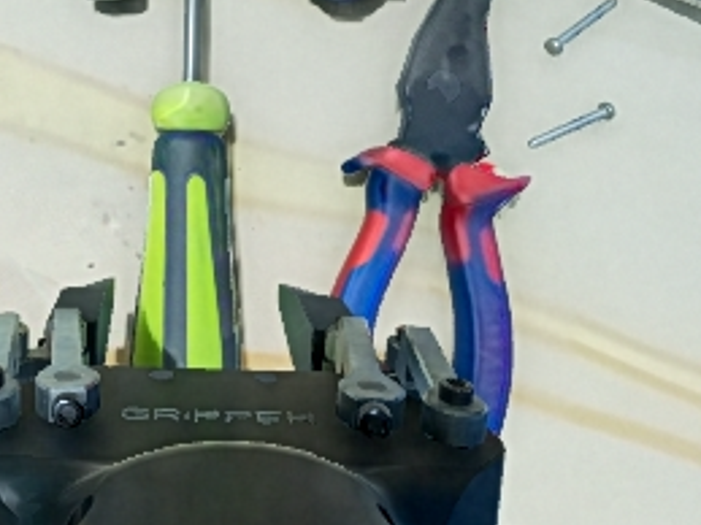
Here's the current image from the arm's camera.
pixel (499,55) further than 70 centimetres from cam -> No.
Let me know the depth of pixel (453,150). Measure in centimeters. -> 26
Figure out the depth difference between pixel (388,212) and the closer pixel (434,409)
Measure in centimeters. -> 12
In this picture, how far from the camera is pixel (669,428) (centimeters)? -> 30
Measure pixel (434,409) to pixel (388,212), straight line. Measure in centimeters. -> 13
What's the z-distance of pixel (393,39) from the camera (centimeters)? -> 27
